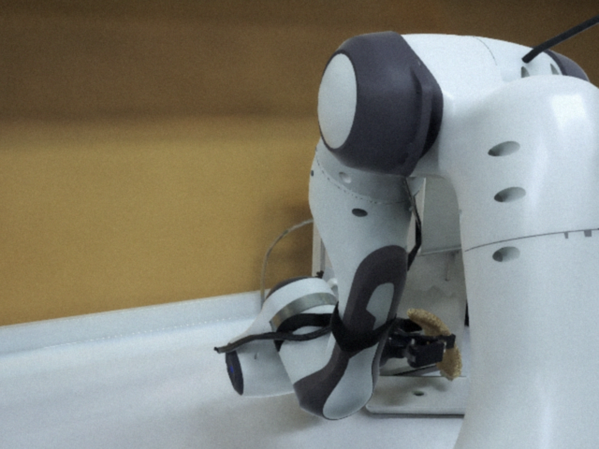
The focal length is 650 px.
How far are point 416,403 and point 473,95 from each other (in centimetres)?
67.9

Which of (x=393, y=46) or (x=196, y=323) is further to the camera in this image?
(x=196, y=323)

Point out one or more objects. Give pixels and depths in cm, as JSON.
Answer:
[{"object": "thin flexible tube", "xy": [274, 240], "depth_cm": 129.9}]

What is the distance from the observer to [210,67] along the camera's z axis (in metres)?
1.236

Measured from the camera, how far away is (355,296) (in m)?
0.647

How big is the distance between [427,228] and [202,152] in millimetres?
515

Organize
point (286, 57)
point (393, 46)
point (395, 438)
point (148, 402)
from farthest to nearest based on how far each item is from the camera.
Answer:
point (286, 57)
point (148, 402)
point (395, 438)
point (393, 46)

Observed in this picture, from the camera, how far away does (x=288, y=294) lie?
79.1 centimetres

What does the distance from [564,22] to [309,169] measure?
755mm

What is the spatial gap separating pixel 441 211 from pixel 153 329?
0.646 metres

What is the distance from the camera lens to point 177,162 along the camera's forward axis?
1.252 meters

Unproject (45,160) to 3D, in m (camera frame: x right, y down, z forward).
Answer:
(-0.448, -0.113, 1.149)

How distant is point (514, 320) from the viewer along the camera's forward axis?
1.197 ft

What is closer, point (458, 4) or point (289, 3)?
point (289, 3)

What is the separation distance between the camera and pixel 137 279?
1.273 m

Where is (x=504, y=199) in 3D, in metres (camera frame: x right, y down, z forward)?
(0.121, -0.015, 0.387)

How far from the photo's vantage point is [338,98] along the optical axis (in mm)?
453

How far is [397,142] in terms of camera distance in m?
0.437
